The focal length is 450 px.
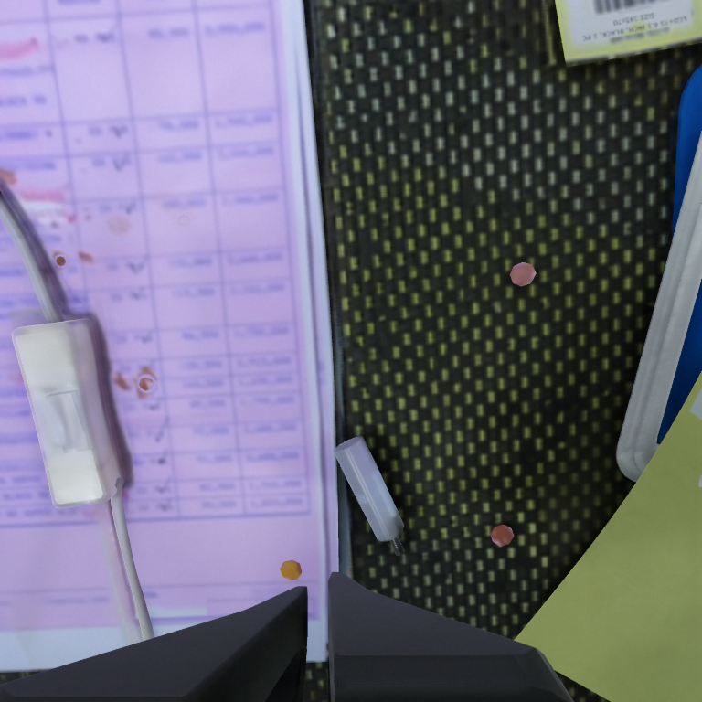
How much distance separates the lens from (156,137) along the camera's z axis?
5.74 inches

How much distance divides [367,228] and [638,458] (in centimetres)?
11.6

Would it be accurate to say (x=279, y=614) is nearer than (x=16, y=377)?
Yes

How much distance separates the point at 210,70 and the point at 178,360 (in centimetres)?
9.4

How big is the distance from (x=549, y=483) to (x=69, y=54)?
0.22m

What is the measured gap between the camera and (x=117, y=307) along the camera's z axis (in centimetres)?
15.3

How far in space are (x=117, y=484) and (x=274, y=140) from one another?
128mm

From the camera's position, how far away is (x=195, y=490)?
162mm

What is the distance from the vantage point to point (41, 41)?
143 millimetres

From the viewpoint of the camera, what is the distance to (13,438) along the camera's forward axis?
16.0 centimetres

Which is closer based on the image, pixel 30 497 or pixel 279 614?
pixel 279 614

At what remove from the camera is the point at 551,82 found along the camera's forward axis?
14.7 centimetres

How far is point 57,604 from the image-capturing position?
169 millimetres

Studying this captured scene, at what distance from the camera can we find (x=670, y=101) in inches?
5.78

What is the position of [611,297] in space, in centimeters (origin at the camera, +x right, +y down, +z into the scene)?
(9.0, -1.8, 15.5)

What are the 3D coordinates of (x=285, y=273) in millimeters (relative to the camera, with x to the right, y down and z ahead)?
(-22, -26, 151)

